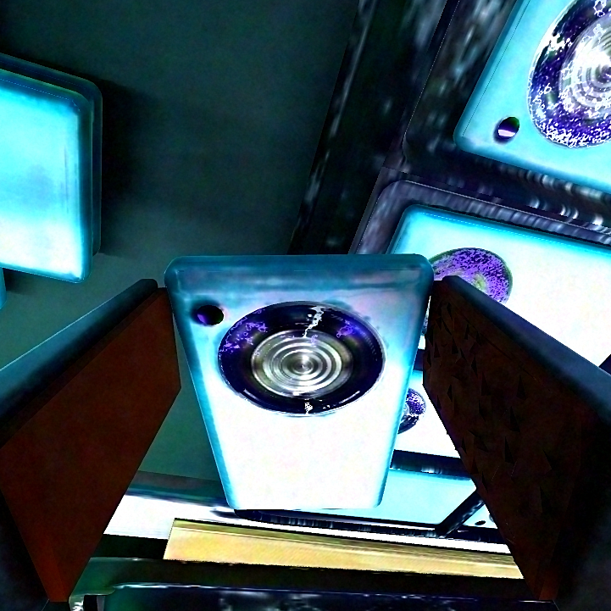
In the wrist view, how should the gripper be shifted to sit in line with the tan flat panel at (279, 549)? 1.5 centimetres to the left; 19.5 centimetres down
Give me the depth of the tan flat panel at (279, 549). approx. 24.9 centimetres
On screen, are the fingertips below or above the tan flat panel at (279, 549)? above
